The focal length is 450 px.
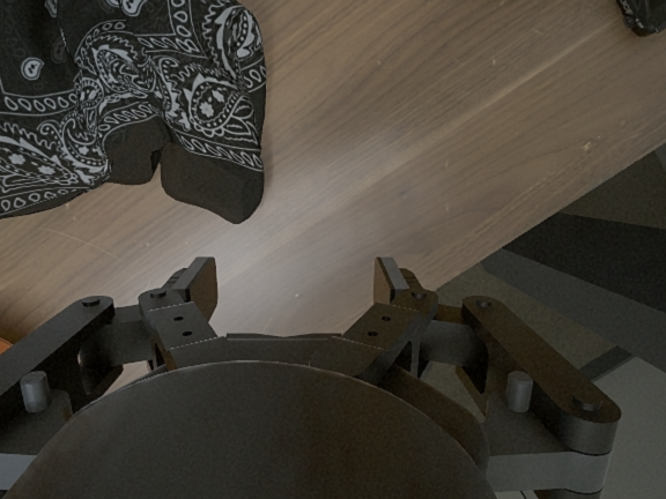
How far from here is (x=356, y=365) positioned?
0.089 m

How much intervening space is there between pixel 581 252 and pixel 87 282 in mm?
755

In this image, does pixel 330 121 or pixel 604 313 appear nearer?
pixel 330 121

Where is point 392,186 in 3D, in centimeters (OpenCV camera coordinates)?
(5.0, -5.3, 38.1)

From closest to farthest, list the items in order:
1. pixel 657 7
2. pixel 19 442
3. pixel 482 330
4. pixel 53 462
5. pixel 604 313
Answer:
pixel 53 462 < pixel 19 442 < pixel 482 330 < pixel 657 7 < pixel 604 313

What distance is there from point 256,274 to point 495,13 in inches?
11.41

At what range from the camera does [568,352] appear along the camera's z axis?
135.5 centimetres

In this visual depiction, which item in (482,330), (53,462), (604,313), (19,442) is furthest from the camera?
(604,313)

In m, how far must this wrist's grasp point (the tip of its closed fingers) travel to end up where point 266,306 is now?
0.217

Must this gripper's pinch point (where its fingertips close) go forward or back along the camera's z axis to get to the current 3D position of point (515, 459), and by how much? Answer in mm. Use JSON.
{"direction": "back", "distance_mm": 98}

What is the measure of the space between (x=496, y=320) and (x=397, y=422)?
81 millimetres

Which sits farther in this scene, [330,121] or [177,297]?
[330,121]

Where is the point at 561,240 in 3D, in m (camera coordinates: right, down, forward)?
(0.432, -0.016, 0.863)

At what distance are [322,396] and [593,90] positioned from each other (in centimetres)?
41.6

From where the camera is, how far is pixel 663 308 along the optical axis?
552 millimetres

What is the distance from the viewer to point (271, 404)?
4.8 cm

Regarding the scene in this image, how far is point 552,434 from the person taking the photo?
9.2 centimetres

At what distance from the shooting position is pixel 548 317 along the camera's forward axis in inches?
52.48

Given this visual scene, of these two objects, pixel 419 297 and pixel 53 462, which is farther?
pixel 419 297

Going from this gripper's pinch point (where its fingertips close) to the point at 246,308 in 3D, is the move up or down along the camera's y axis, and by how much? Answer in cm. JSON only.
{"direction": "down", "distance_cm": 4.0}

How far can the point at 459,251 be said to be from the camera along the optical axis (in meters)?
0.393

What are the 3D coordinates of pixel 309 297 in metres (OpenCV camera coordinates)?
(-0.021, 0.043, 0.394)

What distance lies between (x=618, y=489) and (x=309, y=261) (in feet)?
3.357

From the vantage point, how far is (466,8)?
0.360 m

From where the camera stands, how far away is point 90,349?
130 millimetres

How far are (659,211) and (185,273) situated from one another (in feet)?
4.917

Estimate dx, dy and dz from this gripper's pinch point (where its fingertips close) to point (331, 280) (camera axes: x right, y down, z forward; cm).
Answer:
(1.4, 1.5, 20.7)
